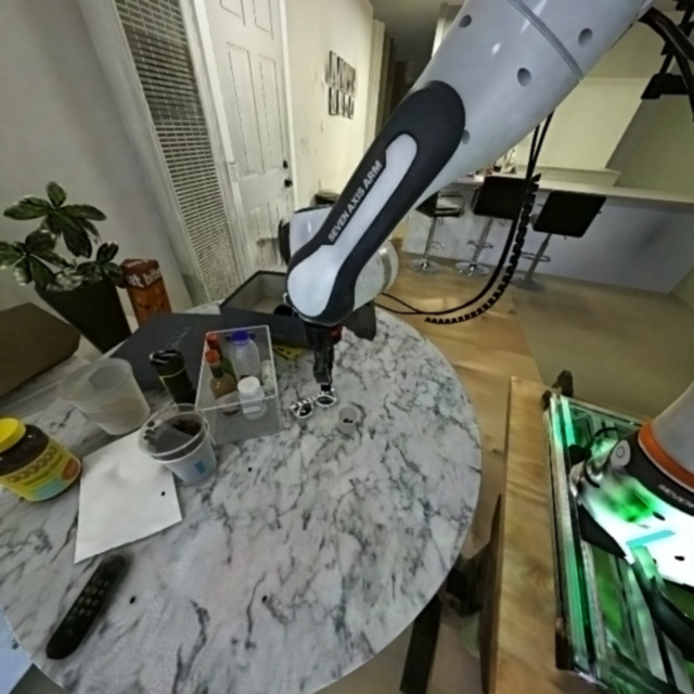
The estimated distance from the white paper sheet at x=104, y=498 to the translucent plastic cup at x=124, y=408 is 16.4 cm.
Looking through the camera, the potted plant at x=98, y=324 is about 85.9 cm away.
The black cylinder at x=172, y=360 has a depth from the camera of 48.8 cm.
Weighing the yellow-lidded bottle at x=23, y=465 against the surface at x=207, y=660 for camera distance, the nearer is the surface at x=207, y=660.
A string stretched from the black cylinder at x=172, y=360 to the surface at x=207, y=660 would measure 43.5 cm.
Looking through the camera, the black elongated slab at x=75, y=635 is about 34.9 cm away.
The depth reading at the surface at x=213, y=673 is 34.2 cm.
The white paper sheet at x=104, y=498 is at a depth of 48.4 cm.
